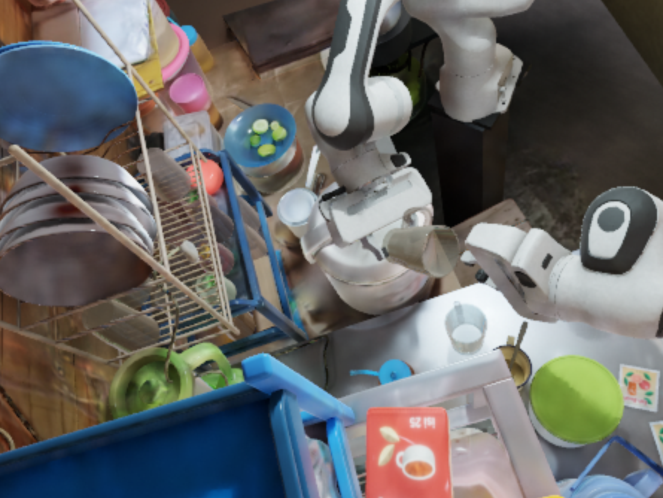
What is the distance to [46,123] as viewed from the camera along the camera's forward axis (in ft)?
2.820

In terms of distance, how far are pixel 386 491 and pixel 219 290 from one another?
48.5 cm

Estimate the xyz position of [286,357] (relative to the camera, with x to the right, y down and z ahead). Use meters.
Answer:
(-0.097, 0.234, 1.258)

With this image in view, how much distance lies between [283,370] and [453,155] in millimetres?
1219

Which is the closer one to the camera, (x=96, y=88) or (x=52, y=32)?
(x=96, y=88)

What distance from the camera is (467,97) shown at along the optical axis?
4.362 feet

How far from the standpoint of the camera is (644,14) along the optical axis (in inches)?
86.43

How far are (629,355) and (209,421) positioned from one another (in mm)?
915

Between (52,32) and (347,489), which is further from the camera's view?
(52,32)

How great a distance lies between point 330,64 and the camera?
2.716 feet

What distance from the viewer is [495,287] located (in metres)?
0.892

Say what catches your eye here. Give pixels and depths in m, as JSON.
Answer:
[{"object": "blue vacuum flask", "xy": [644, 479], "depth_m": 0.771}, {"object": "blue plate", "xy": [11, 82], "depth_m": 0.777}, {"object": "wire dish rack", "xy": [63, 190], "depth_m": 0.532}, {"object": "translucent mug", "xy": [410, 248], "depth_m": 0.897}, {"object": "blue plastic rack", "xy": [283, 325], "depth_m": 1.206}]

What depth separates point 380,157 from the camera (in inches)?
37.81

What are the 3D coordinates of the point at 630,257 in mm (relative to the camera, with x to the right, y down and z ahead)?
(348, 10, 679)

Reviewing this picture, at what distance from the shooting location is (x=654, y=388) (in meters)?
1.069

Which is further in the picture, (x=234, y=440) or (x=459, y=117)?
(x=459, y=117)

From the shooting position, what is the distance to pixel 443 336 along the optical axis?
120.0 centimetres

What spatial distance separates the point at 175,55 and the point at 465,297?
96.9cm
